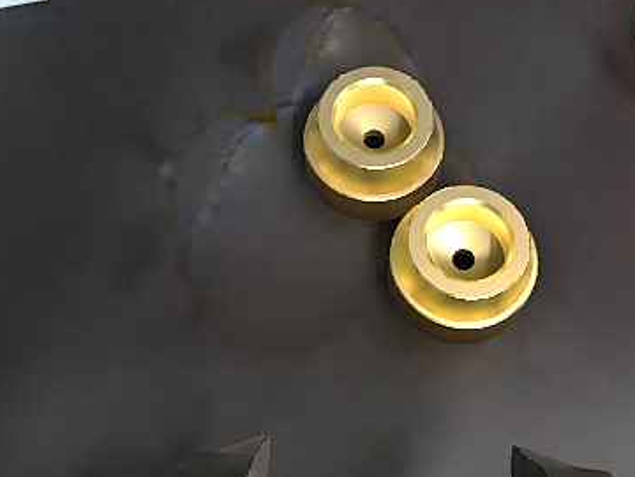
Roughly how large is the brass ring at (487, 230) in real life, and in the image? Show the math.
Actual size: about 4.4 cm
Edge pixels: (463, 185), (463, 344)
Apparent size = 344 - 185 = 159 px
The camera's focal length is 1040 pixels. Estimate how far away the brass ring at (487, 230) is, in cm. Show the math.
Distance from the camera = focal length * actual size / apparent size = 1040 * 4.4 / 159 = 28.8 cm
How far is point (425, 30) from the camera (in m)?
0.329
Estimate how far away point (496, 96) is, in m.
0.319
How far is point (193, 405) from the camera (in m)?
0.281
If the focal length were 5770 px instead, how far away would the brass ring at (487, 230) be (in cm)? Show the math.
Distance from the camera = focal length * actual size / apparent size = 5770 * 4.4 / 159 = 159.7 cm
